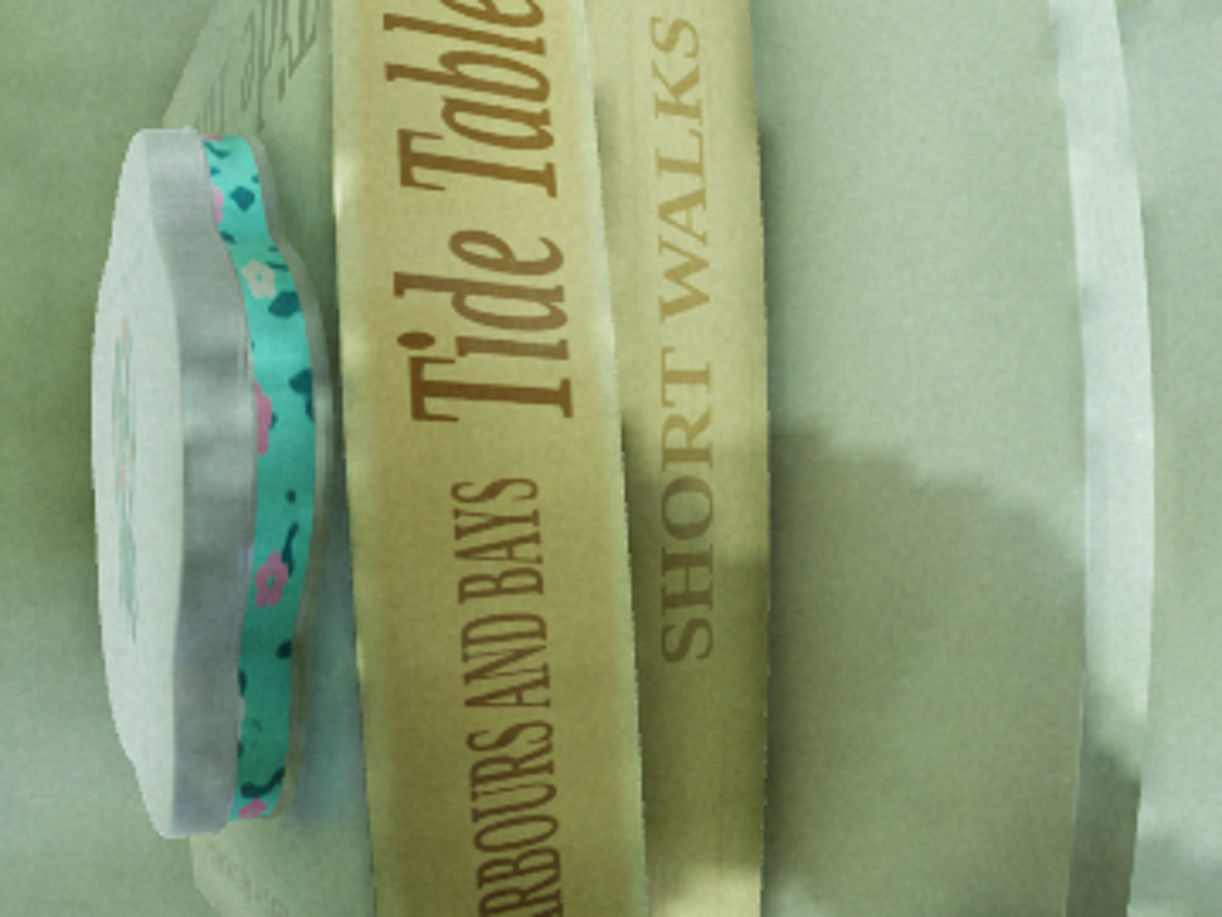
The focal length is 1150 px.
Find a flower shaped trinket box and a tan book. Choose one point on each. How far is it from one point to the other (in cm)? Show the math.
Flower shaped trinket box: pixel (242, 225), depth ≈ 15.8 cm
Tan book: pixel (446, 25), depth ≈ 14.8 cm
Offset in the image plane ≈ 4.0 cm
Depth offset = 15.8 - 14.8 = 1.0 cm
Straight-line distance = √(offset in the image plane² + depth offset²) = √(4.0² + 1.0²) = 4.1 cm
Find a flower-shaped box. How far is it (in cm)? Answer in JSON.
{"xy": [184, 361], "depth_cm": 13.4}
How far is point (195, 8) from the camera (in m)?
0.272
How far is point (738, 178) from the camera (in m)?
0.174
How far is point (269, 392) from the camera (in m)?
0.139
